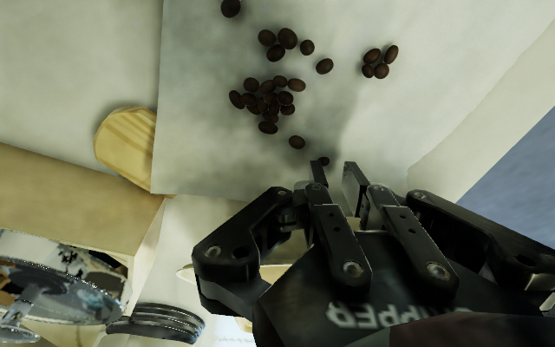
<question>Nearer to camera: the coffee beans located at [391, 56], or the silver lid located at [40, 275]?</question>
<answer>the coffee beans</answer>
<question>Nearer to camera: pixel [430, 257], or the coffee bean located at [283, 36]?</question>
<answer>pixel [430, 257]</answer>
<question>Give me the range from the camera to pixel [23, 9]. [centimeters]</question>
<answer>12.3 centimeters</answer>
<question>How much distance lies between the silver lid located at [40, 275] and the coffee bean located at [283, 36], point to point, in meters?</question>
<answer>0.200 meters</answer>
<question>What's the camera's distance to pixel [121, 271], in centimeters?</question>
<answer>26.4 centimeters</answer>
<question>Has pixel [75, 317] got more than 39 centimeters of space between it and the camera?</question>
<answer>no</answer>
